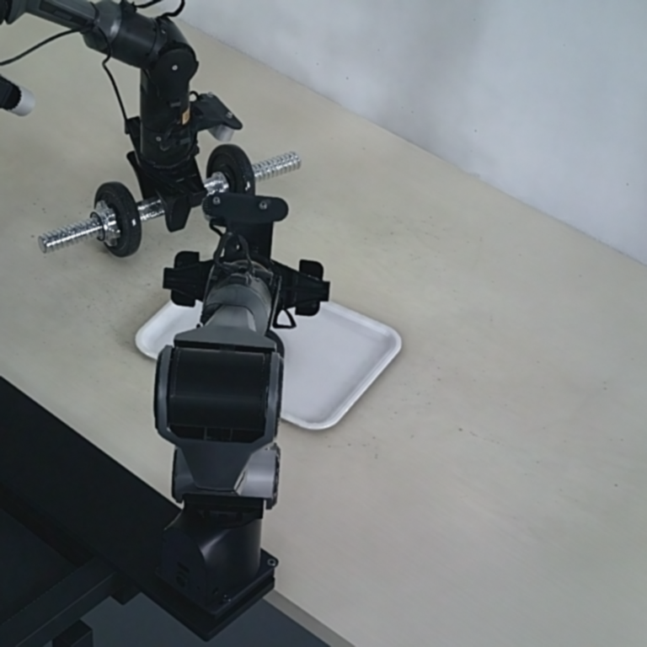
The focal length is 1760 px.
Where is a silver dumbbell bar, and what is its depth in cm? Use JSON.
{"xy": [66, 233], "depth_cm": 206.0}
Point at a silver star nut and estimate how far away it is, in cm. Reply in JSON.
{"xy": [101, 210], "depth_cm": 208.2}
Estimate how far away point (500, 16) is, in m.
2.14
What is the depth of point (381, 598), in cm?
174.8
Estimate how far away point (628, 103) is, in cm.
207.6
